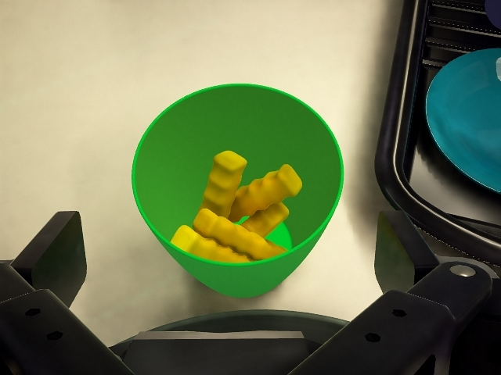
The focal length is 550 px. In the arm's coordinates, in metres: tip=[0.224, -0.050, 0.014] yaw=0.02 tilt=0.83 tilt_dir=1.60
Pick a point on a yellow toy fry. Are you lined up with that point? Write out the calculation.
Yellow toy fry: pixel (254, 195)
Going straight down, the gripper lands at: (238, 288)
Offset right in the image ~ 0.007 m
Offset up in the image ~ 0.044 m
Image right, in the arm's axes = (cos(yaw), sin(yaw)) = (cos(0.02), sin(0.02)) = (1.000, 0.020)
Image up, in the arm's axes = (-sin(yaw), cos(yaw)) = (-0.020, 1.000)
Move = offset right * image right + offset up * image up = 0.007 * (1.000, 0.020) + 0.044 * (-0.020, 1.000) = (0.006, 0.044) m
New position = tip + move = (0.224, -0.050) + (0.006, 0.044) = (0.230, -0.006) m
Length of the move = sqrt(0.006**2 + 0.044**2) = 0.044 m
Lined up (within 0.02 m)? 0.044 >= 0.02, so no
